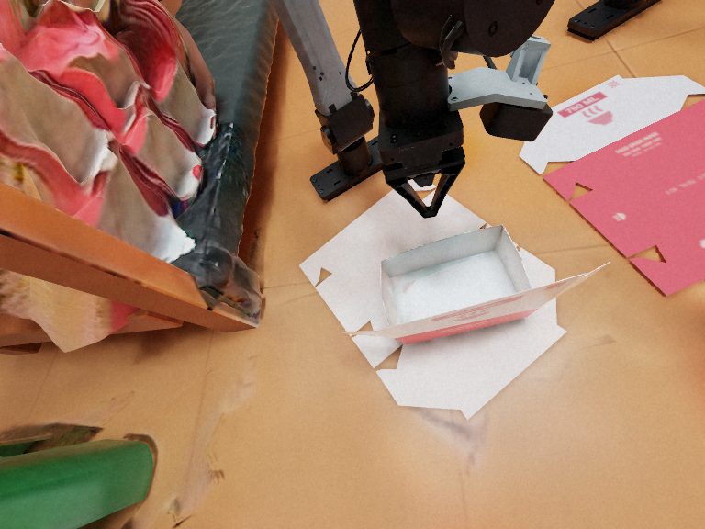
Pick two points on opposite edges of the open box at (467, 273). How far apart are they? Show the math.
True size ≈ 13.2 cm
Opposite edges: (458, 234), (481, 327)
Apparent size = √((481 − 458)² + (327 − 234)²) = 96 px
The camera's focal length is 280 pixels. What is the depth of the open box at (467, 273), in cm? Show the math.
Depth = focal length × true size ÷ apparent size = 280 × 13.2 ÷ 96 = 38.5 cm
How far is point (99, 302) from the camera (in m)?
0.36
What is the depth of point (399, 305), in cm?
43.3
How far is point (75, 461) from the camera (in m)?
0.36
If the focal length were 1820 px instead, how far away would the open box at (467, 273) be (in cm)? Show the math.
Depth = focal length × true size ÷ apparent size = 1820 × 13.2 ÷ 96 = 250.2 cm
